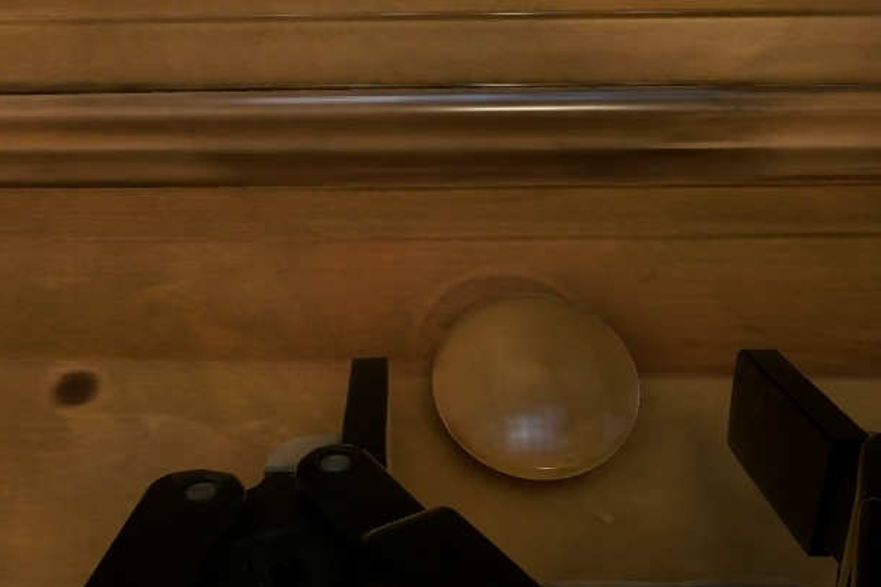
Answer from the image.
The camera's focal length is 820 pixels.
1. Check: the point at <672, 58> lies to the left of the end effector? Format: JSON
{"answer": false}
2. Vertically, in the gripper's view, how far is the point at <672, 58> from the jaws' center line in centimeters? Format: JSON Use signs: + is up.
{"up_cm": 5.7}
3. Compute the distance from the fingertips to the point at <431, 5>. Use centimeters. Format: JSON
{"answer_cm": 15.5}
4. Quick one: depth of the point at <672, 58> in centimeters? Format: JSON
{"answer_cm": 26.2}
